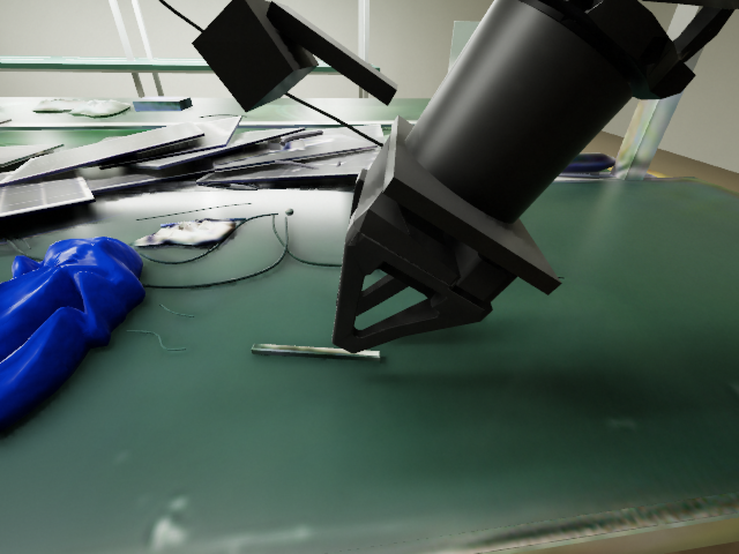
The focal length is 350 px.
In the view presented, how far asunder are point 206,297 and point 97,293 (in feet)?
0.210

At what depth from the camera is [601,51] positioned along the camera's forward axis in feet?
0.330

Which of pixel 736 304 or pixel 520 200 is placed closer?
pixel 520 200

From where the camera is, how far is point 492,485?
0.153 metres

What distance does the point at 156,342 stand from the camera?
0.222m

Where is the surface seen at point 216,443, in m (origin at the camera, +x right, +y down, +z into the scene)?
(-0.072, 0.079, 0.167)

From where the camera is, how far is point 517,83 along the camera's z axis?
10.6 cm

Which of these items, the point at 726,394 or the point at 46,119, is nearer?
the point at 726,394

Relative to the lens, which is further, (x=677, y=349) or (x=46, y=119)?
(x=46, y=119)

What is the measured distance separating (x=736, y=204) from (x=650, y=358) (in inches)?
15.05

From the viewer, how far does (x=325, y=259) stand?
31.0cm

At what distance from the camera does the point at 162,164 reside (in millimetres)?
418

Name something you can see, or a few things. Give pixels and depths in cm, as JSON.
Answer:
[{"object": "white crumpled tissue", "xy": [203, 236], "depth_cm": 32.2}, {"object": "blue box", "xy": [161, 103], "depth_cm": 91.0}, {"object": "thin stick", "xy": [306, 351], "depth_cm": 21.0}, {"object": "blue cloth", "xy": [42, 294], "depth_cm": 19.8}]

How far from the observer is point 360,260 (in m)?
0.135

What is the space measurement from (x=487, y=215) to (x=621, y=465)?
0.135 metres

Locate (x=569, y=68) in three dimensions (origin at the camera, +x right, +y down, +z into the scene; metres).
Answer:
(0.057, -0.060, 0.101)

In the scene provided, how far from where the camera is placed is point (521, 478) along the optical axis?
15.6cm

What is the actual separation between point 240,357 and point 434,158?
0.530 ft
